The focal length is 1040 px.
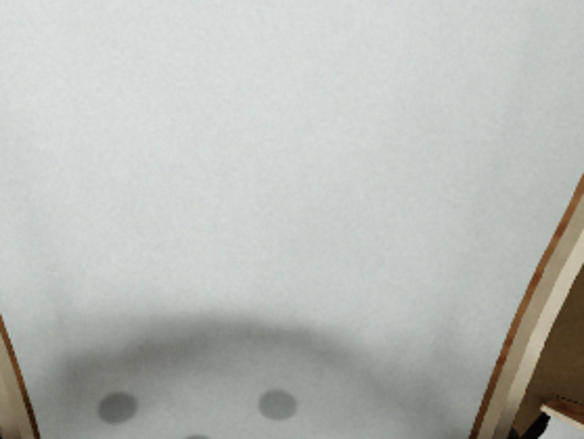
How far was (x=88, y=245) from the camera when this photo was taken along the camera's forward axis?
116 mm

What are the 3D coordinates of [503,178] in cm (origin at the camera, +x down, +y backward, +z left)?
(-0.4, -11.4, -2.3)

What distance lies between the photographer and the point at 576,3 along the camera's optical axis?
106mm

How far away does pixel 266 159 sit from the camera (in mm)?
115

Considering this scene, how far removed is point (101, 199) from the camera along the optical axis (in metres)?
0.114

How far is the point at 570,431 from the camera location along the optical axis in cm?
58.8

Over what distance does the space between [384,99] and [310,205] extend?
0.014m

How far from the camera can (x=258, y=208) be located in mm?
117

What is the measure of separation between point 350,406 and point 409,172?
32 millimetres

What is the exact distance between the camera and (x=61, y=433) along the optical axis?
0.404ft

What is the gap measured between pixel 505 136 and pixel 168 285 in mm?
41

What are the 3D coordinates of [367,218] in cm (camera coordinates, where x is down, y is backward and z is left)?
(0.0, -11.8, -0.9)

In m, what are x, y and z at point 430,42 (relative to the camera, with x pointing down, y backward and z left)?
(-0.018, -0.111, -0.014)

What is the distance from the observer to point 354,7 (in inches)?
4.35

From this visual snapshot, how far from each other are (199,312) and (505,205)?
37mm

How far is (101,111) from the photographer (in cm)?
11.1

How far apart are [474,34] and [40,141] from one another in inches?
1.84

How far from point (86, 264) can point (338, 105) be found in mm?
33
